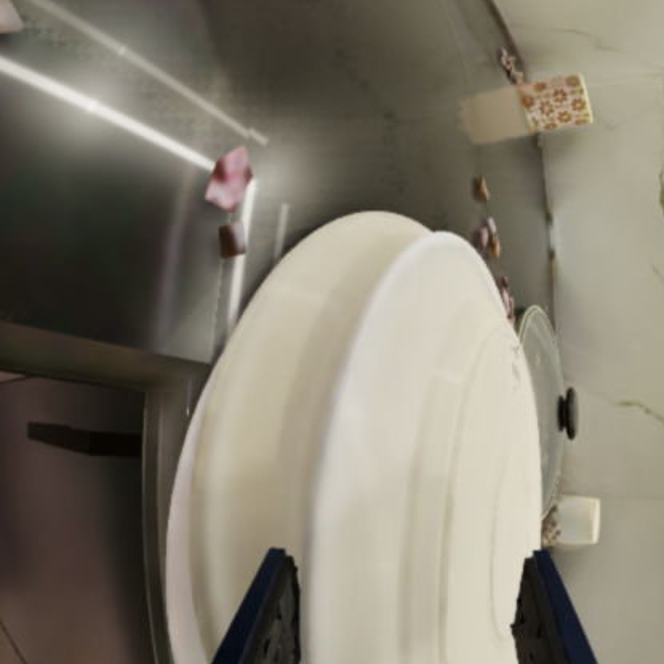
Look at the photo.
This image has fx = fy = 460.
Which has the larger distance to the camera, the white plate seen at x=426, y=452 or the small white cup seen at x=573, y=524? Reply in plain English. That's the small white cup.
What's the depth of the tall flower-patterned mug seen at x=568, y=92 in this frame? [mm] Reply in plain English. About 518 mm from the camera.
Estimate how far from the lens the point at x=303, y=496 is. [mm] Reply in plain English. I'd say 128 mm.
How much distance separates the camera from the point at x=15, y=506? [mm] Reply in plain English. Approximately 346 mm.
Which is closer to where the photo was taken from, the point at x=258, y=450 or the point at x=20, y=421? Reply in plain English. The point at x=258, y=450 is in front.
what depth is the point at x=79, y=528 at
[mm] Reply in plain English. Roughly 234 mm from the viewpoint.
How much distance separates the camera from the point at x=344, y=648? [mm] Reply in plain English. It's about 89 mm away.
